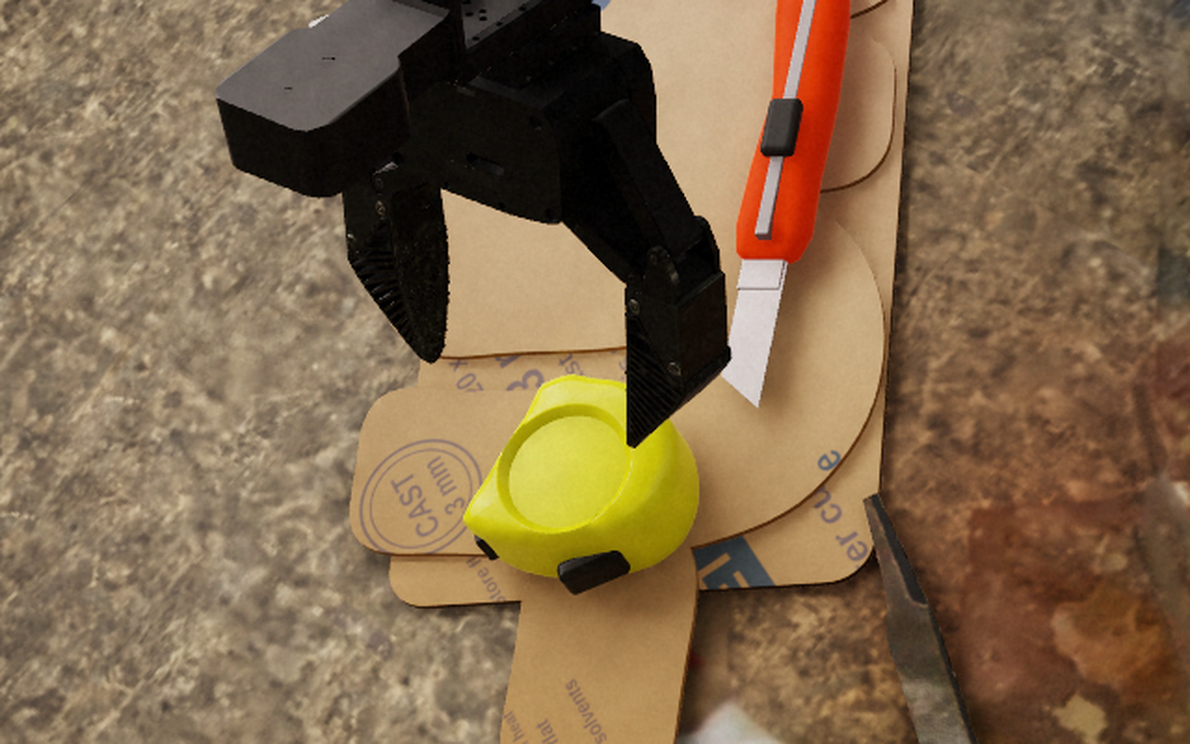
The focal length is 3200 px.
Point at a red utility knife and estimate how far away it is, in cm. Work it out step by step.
Position in the image: (776, 207)
Opposite edges: (744, 193), (818, 207)
Size in the image = √((818 − 744)² + (207 − 193)²) = 75 px
Real size ≈ 3.0 cm
Depth = focal length × real size / size in the image = 3200 × 3.0 / 75 = 128.0 cm
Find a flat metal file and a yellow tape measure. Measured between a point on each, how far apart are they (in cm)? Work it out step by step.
Flat metal file: at (908, 601), depth ≈ 118.8 cm
Yellow tape measure: at (633, 516), depth ≈ 120.5 cm
Offset across the image ≈ 10.7 cm
Depth offset = 120.5 − 118.8 = 1.7 cm
Distance = √(offset across the image² + depth offset²) = √(10.7² + 1.7²) = 10.8 cm
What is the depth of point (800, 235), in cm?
126.9
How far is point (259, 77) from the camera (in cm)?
101.7
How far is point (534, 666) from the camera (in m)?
1.232
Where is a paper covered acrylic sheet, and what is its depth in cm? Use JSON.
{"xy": [828, 525], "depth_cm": 122.1}
